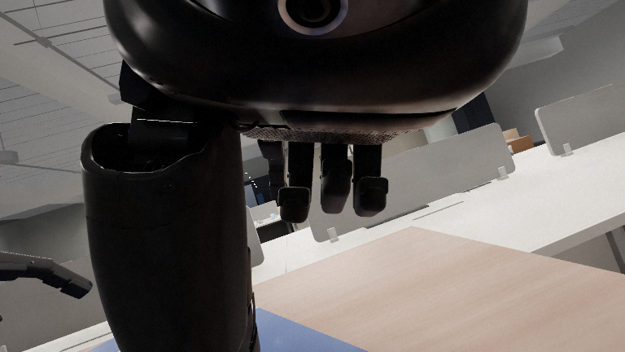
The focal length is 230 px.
In terms of distance to the camera, between the spot at <16, 290> and the spot at <504, 271> the larger belongs to the spot at <16, 290>.
Looking through the camera, the spot at <487, 75> is about 0.041 m away.
The straight-line distance between the spot at <441, 288> and the spot at <447, 179> is 1.134 m.
The 3D distance between the spot at <147, 98> and the spot at <487, 75> comes to 0.070 m.
The spot at <417, 180> sits 1.184 m from the camera.
The spot at <447, 179> appears at a camera distance of 1.202 m.
The distance from the camera to the spot at <147, 98> comes out to 0.052 m.
In camera coordinates, the spot at <441, 288> has a depth of 0.232 m.
